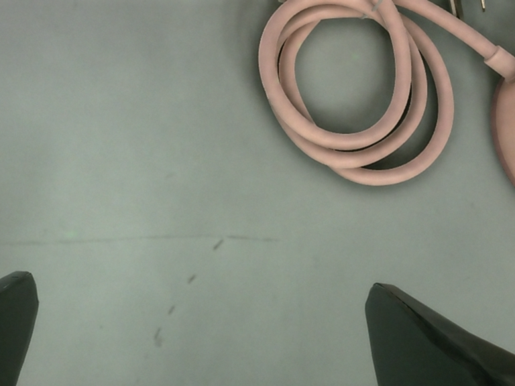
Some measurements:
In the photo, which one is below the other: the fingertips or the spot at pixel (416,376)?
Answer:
the spot at pixel (416,376)
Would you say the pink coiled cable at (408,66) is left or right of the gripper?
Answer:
right
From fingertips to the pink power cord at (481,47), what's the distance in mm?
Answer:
225
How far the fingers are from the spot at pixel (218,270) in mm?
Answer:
108
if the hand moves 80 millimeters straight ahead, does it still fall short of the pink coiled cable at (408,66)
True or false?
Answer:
true
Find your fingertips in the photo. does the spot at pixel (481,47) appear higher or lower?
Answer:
higher
